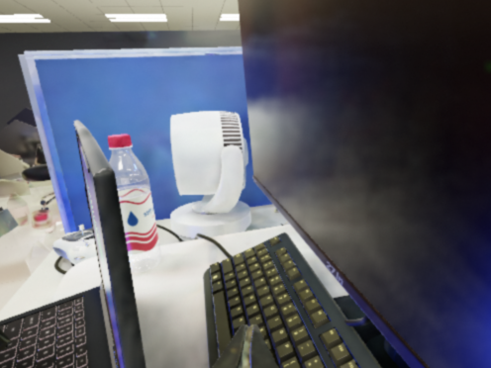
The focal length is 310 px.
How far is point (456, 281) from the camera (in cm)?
12.2
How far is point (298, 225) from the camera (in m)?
0.313
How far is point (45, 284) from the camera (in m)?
0.597
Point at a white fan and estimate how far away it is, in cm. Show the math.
Location: (217, 162)
Edge pixels: (175, 177), (245, 173)
Span in pixels = √((245 - 175)² + (177 - 173)²) = 70 px
True span ≈ 15.0 cm
Depth = focal length · true span / span in pixels = 310 · 15.0 / 70 = 66.4 cm
